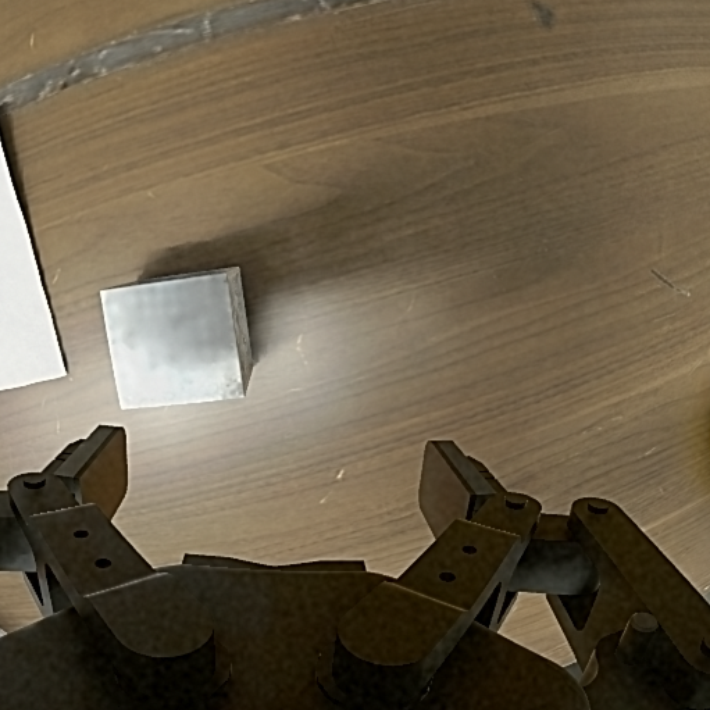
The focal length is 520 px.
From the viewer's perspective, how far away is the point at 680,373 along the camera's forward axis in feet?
0.959

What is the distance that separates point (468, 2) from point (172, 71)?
163 millimetres

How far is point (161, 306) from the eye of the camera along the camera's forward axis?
19.6 centimetres

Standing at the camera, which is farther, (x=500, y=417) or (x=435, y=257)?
(x=500, y=417)

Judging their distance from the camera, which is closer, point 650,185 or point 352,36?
point 352,36

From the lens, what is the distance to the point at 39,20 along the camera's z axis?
201 millimetres

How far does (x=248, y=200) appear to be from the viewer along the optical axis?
239 mm

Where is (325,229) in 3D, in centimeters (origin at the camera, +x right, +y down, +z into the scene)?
(-1.4, -6.0, 24.7)

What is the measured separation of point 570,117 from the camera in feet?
0.819

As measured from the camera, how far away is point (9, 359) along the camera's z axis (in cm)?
23.8

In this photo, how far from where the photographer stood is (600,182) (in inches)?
10.22

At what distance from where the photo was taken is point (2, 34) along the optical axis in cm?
19.9

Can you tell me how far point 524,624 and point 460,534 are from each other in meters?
0.300

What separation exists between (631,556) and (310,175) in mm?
213

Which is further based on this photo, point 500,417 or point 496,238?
point 500,417

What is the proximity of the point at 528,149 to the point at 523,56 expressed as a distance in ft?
0.173

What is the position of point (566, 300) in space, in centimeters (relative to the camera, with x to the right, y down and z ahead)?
(11.7, -2.7, 27.1)
